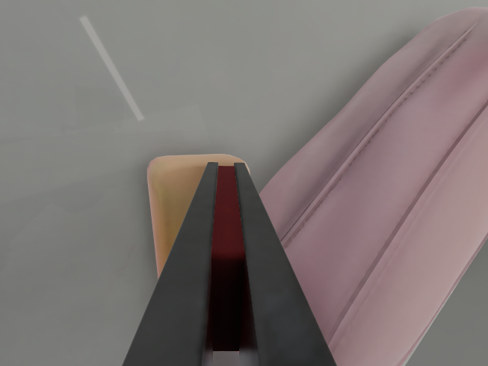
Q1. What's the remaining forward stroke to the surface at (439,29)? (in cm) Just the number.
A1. 6.6

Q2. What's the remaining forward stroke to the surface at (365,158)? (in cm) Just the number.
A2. 1.4

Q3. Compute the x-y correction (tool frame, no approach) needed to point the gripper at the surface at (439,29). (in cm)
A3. right: 11.1 and up: 6.3

